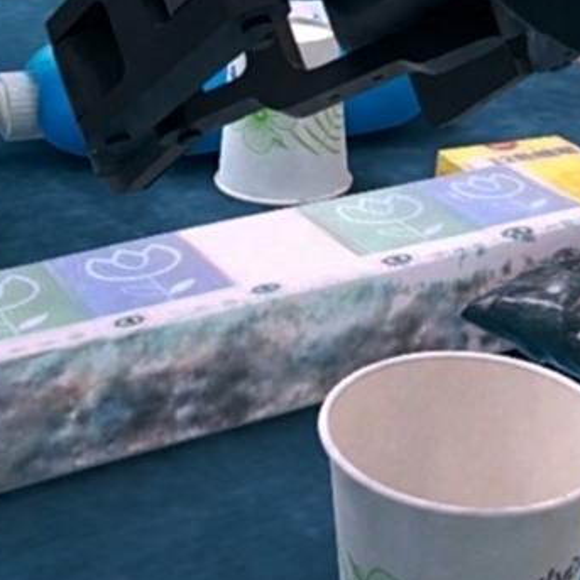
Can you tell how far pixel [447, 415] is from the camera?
34 centimetres.
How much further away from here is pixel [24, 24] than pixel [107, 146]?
72 centimetres.
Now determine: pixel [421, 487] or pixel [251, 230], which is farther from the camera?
Pixel [251, 230].
